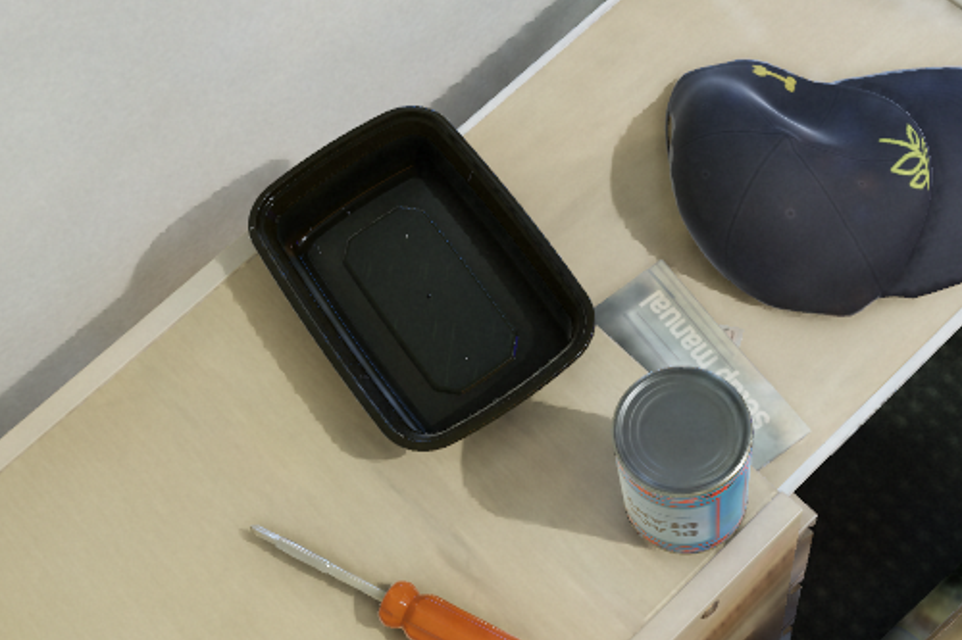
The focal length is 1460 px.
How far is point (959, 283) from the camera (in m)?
0.951
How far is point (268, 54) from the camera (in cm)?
101.8
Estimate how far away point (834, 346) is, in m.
0.944
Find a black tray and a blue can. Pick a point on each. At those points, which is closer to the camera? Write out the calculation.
Black tray: at (376, 243), depth ≈ 96.4 cm
Blue can: at (662, 460), depth ≈ 77.1 cm
Compare the depths: 77.1 < 96.4
Closer: blue can
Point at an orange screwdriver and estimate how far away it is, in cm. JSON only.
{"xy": [435, 621], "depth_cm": 83.4}
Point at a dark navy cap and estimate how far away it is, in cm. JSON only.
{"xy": [955, 152], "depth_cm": 95.5}
